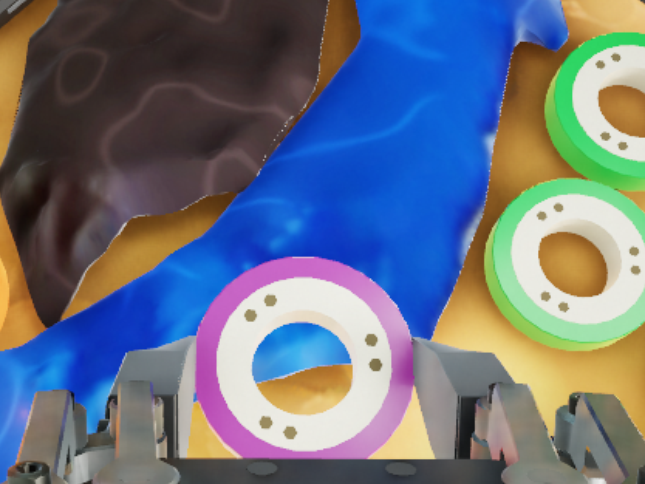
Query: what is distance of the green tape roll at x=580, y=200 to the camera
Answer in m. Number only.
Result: 0.303
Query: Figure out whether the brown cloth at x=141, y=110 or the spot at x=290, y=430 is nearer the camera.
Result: spot at x=290, y=430
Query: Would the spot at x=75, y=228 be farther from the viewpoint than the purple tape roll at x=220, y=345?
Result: yes
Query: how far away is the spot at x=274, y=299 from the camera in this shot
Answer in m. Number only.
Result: 0.231
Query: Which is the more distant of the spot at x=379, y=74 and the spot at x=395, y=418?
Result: spot at x=379, y=74
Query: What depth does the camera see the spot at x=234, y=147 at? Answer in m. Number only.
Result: 0.283
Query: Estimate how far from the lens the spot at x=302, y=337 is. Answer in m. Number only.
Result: 0.279
